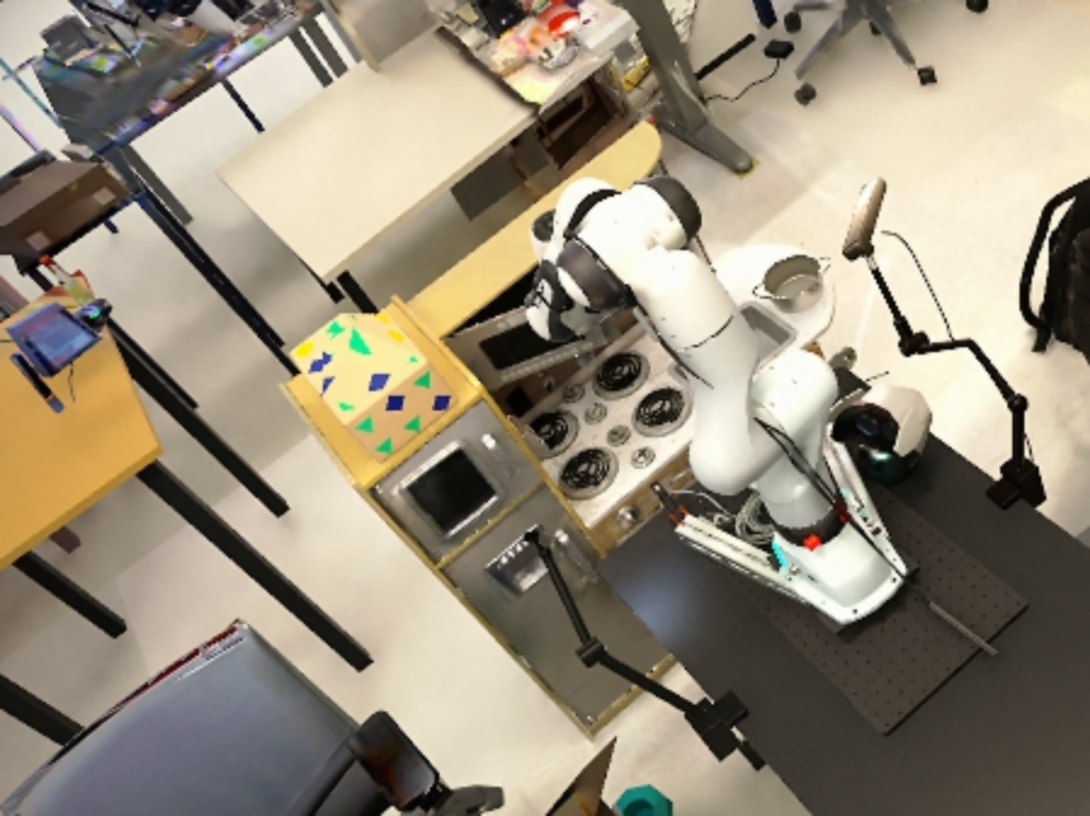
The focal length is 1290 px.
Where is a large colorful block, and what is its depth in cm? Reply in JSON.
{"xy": [409, 399], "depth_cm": 220.5}
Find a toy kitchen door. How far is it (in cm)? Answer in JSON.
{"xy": [467, 457], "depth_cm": 232.5}
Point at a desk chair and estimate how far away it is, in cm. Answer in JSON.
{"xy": [904, 49], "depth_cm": 398.1}
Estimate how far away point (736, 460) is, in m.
1.82
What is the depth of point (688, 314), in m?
1.71
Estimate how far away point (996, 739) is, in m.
1.88
